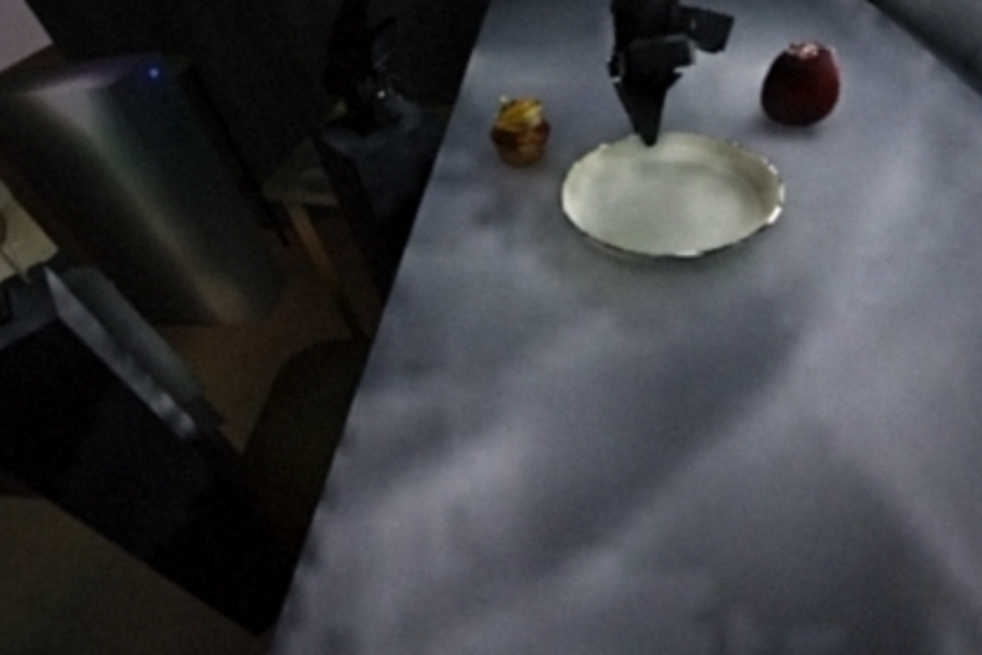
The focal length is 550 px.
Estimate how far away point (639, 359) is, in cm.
41.3
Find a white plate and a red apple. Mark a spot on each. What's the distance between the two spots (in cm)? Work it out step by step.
White plate: pixel (639, 185), depth ≈ 56.6 cm
Red apple: pixel (789, 94), depth ≈ 57.1 cm
Difference across the image ≈ 18.2 cm
Depth difference = 57.1 - 56.6 = 0.5 cm
Distance = √(difference across the image² + depth difference²) = √(18.2² + 0.5²) = 18.2 cm
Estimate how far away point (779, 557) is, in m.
0.301
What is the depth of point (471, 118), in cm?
74.8
